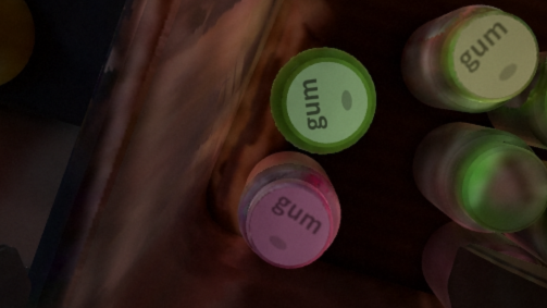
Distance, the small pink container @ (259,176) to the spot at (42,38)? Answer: 160 mm
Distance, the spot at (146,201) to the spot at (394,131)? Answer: 165 mm
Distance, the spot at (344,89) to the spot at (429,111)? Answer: 103 mm
